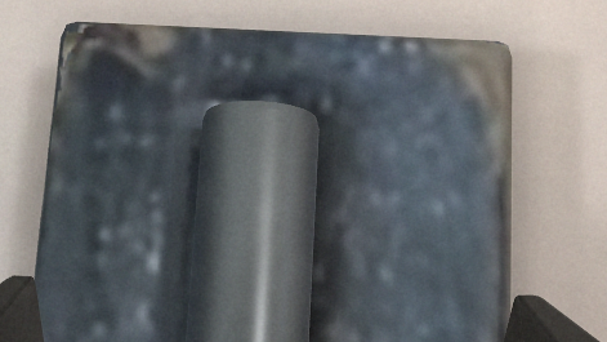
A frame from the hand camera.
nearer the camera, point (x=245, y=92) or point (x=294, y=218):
Point (x=294, y=218).
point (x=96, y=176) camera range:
0.188 meters.
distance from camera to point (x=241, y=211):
0.162 meters.
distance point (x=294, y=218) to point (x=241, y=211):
0.010 meters.
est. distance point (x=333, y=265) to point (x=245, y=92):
0.041 meters.
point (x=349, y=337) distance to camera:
0.183 meters.
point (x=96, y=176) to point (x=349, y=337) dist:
0.063 meters.
